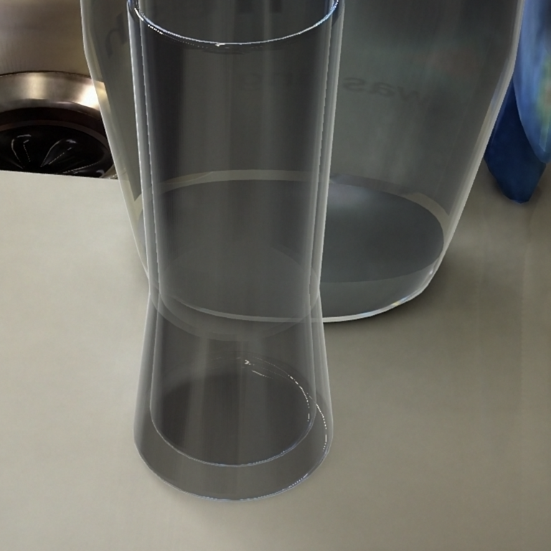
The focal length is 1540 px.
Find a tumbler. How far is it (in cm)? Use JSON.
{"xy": [270, 135], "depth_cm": 26.8}
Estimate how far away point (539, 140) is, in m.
0.34
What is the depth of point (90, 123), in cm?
78.3
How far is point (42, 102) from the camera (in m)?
0.79
